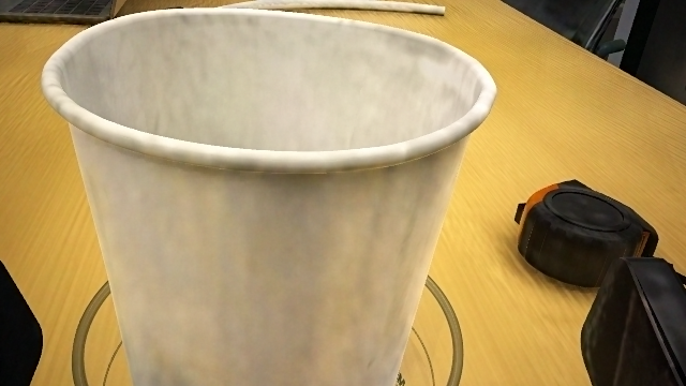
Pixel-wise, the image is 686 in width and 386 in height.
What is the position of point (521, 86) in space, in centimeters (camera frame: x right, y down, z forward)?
(20.4, -12.2, 66.8)

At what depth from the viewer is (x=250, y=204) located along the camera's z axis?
79mm

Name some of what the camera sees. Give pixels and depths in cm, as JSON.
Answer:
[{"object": "small tape measure", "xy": [579, 216], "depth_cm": 34.5}, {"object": "white paper cup", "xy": [282, 252], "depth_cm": 8.4}]

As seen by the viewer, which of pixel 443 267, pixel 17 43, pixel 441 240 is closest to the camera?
pixel 443 267

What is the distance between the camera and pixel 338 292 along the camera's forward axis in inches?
3.65

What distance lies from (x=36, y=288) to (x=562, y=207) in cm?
30.0

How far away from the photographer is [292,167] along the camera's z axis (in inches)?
2.88

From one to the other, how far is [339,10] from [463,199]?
603 mm

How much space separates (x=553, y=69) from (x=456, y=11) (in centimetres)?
31.3

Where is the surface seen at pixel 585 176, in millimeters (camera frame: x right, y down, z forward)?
(198, -14, 475)

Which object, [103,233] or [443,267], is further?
[443,267]

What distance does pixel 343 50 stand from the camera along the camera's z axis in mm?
153

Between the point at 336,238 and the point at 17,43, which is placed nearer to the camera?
the point at 336,238

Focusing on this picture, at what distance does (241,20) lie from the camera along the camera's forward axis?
14.9cm

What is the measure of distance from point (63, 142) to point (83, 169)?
408 mm

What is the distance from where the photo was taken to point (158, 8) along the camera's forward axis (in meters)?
0.862

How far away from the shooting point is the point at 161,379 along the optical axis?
0.359ft

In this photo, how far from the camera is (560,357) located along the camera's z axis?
0.292 metres
